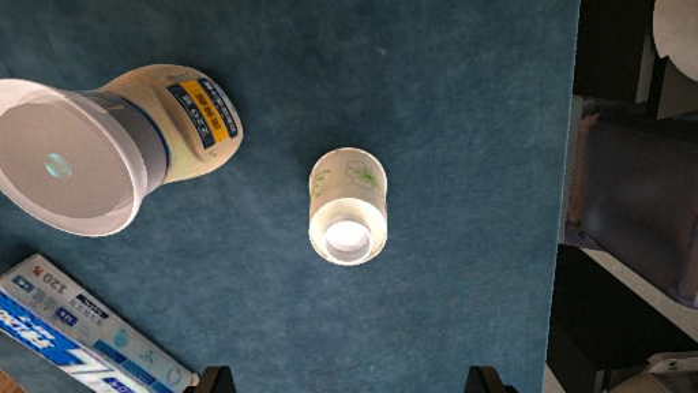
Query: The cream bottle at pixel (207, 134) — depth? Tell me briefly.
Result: The depth is 18.8 cm.
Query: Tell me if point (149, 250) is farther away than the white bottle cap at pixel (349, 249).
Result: yes
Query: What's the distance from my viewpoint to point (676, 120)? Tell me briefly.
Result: 29.8 cm or so.
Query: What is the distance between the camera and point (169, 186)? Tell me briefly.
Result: 27.3 cm.
